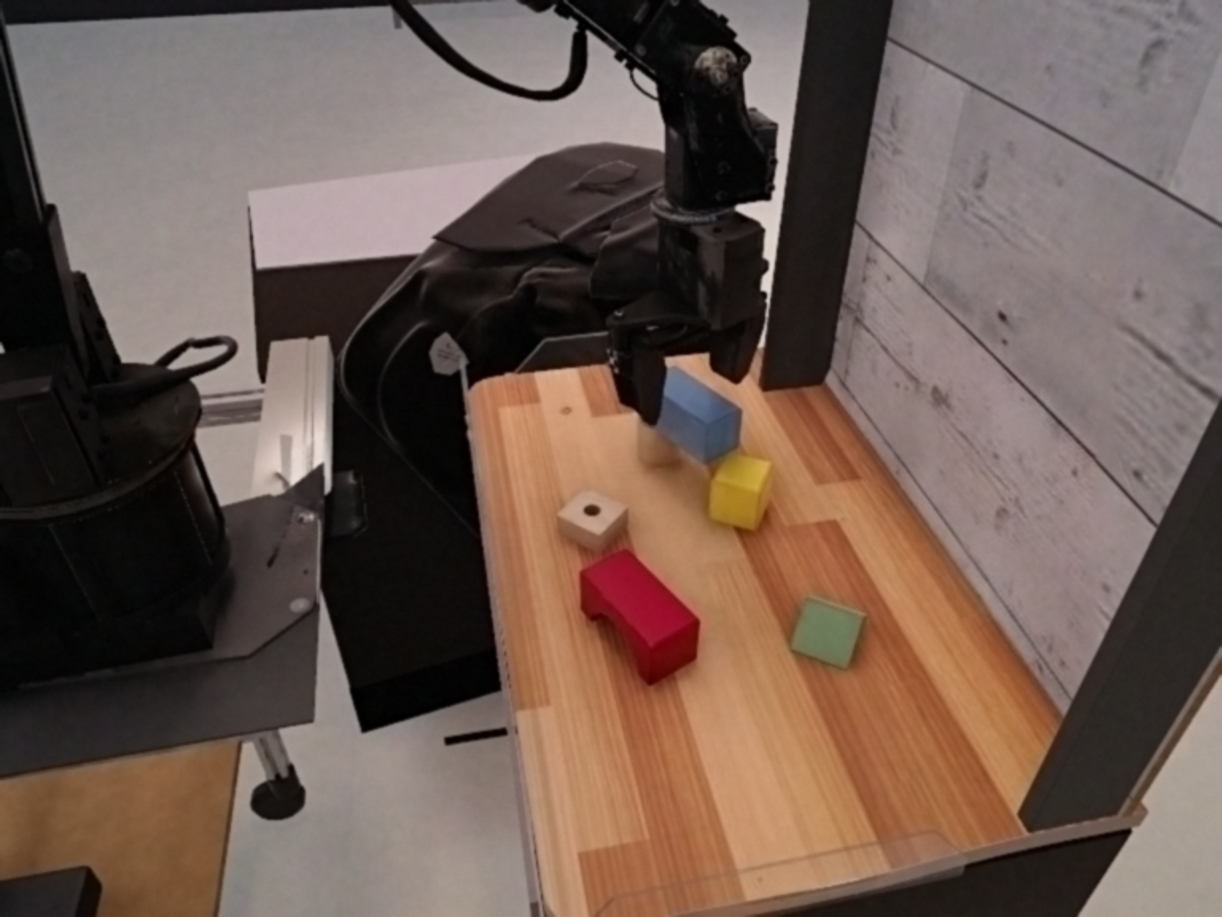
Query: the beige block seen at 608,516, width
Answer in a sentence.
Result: Measured across, the beige block seen at 608,516 comes to 35mm.
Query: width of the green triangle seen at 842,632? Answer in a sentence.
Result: The width of the green triangle seen at 842,632 is 30mm.
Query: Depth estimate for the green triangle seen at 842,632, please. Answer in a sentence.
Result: Relative to the camera, the green triangle seen at 842,632 sits at a depth of 437mm.
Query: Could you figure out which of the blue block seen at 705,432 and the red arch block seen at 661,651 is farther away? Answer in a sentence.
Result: Between the blue block seen at 705,432 and the red arch block seen at 661,651, the object deeper in the scene is the blue block.
